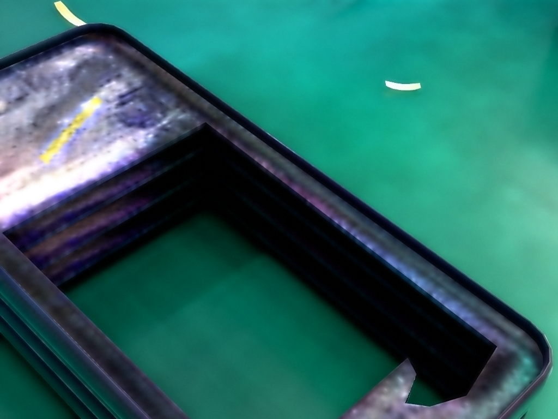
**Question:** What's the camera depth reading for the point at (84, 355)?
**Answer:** 18.2cm.

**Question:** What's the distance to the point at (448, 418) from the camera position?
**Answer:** 18.1cm.

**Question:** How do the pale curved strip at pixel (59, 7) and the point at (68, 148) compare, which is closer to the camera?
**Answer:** The point at (68, 148).

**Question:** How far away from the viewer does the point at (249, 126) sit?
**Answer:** 23.9cm.

